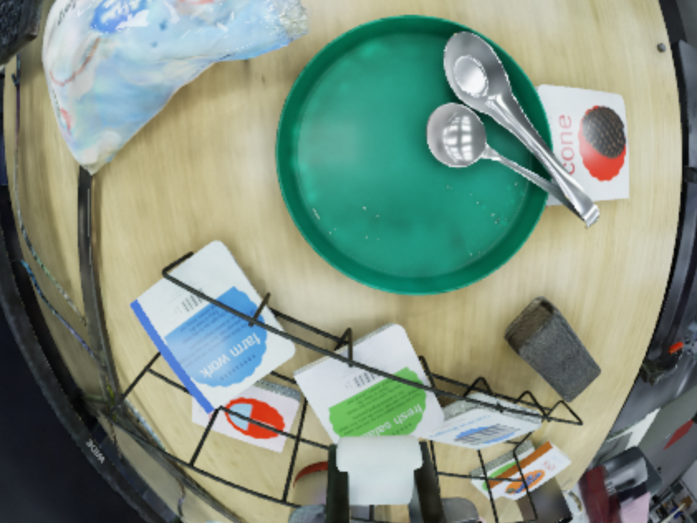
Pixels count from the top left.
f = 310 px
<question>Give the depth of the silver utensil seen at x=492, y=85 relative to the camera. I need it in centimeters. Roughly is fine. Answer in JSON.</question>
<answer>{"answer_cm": 17}</answer>
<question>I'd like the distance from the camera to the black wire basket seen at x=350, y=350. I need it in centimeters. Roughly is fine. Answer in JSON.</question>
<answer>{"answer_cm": 20}</answer>
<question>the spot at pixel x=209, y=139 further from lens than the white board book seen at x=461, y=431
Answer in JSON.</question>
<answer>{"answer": false}</answer>
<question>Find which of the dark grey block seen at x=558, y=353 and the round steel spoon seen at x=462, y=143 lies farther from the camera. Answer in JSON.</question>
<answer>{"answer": "dark grey block"}</answer>
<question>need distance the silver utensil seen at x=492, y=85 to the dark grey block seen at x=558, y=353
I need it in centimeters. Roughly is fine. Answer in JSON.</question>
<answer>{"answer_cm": 22}</answer>
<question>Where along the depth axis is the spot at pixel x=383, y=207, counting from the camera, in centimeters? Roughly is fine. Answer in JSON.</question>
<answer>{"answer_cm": 20}</answer>
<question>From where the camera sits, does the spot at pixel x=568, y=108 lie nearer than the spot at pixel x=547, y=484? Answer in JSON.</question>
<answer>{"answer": true}</answer>
